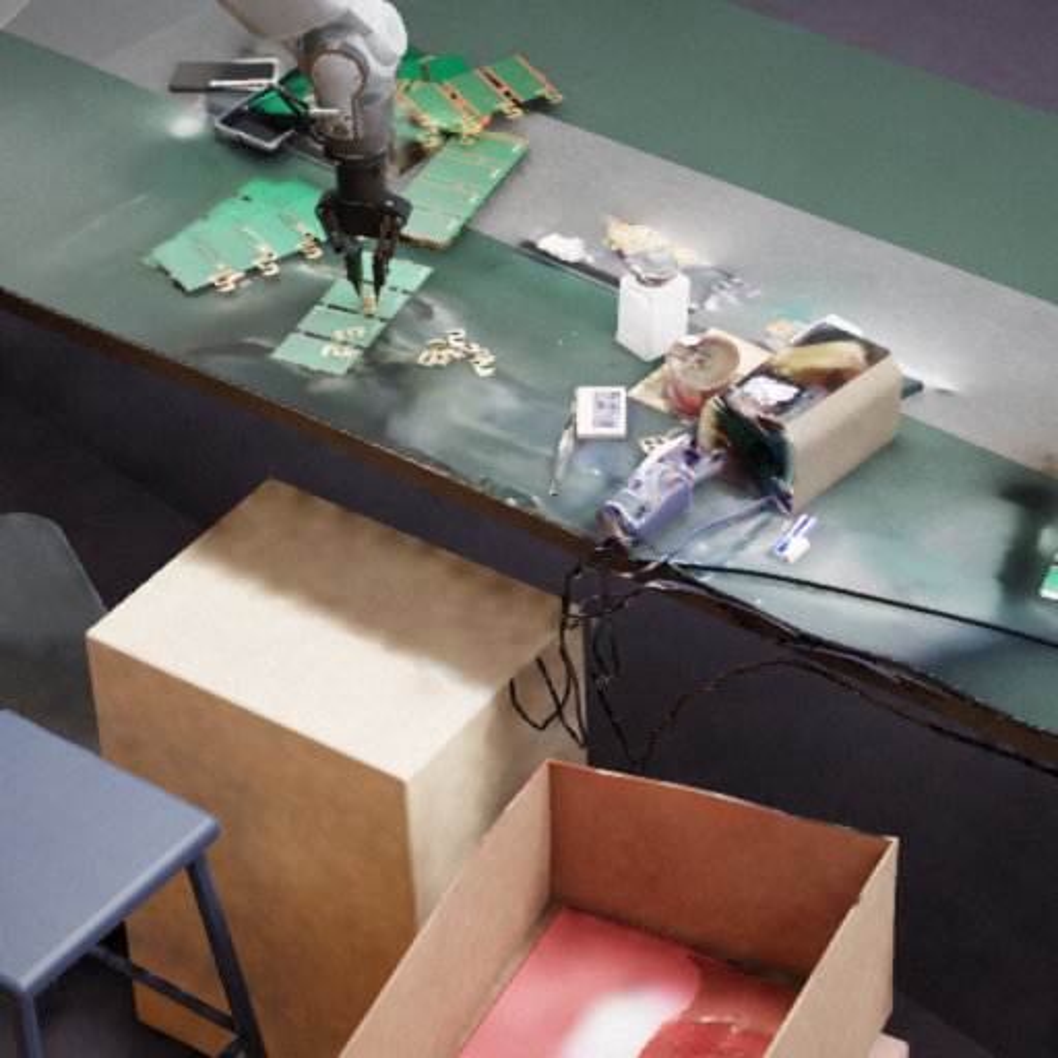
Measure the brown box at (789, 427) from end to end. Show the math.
Actual span ~ 19.4 cm
Endpoints: (723, 477), (890, 352)
Span in pixels = sqrt((890 - 723)**2 + (477 - 352)**2) = 209 px
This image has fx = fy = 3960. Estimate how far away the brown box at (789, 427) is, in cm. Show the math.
Depth = focal length * actual span / span in pixels = 3960 * 19.4 / 209 = 367.6 cm
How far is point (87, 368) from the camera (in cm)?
513.5
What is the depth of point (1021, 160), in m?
4.106
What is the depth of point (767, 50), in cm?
429.0
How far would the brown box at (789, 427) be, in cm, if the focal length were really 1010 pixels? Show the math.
Depth = focal length * actual span / span in pixels = 1010 * 19.4 / 209 = 93.8 cm
